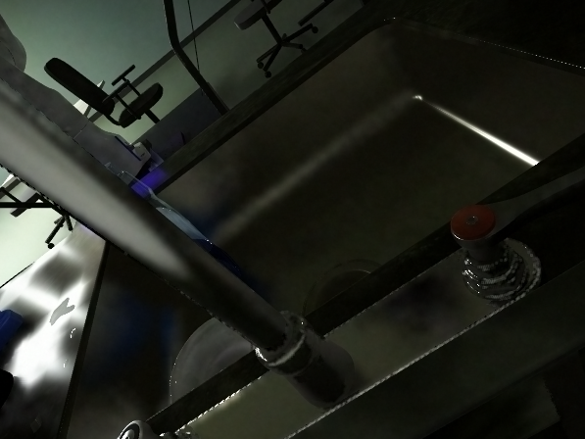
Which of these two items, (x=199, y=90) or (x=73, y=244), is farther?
(x=199, y=90)

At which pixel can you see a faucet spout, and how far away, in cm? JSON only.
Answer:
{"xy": [189, 264], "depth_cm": 13.7}

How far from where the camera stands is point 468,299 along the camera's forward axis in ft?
0.633

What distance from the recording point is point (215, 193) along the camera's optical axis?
640mm

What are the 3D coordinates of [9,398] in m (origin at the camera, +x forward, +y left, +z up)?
(0.439, 0.323, -0.204)

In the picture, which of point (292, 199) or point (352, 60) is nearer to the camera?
point (352, 60)

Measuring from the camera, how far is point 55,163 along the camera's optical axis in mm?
106

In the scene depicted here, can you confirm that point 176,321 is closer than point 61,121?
Yes

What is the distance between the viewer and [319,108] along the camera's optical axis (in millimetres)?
606

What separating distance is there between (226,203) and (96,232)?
0.535 metres

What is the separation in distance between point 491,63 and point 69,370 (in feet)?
1.766

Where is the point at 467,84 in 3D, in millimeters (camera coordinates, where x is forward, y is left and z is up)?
(458, -207, 159)

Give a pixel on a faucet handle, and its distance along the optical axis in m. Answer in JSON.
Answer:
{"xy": [480, 239], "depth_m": 0.164}

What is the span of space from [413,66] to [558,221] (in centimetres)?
42.0

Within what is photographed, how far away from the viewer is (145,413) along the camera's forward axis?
44.5cm

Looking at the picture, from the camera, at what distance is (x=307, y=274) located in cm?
52.0

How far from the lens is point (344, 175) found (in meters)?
0.603

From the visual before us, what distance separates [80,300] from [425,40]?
55.3 centimetres

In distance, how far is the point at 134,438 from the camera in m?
0.199
